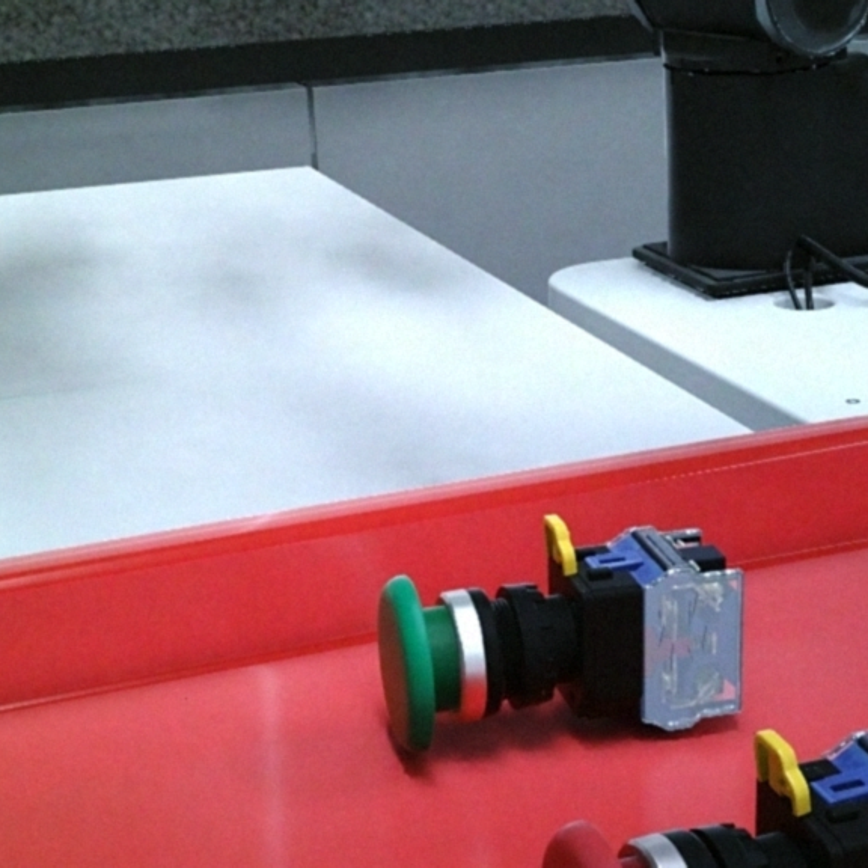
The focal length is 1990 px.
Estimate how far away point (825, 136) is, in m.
0.82
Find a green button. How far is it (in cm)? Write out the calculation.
Position in the image: (603, 659)
Edge pixels: (378, 644), (742, 610)
Apparent size = sqrt((742 - 378)**2 + (644 - 610)**2) = 366 px
Real size ~ 7.8 cm
Depth = focal length * real size / apparent size = 1990 * 7.8 / 366 = 42.4 cm
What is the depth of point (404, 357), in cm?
73.6
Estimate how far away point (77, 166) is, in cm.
115.1
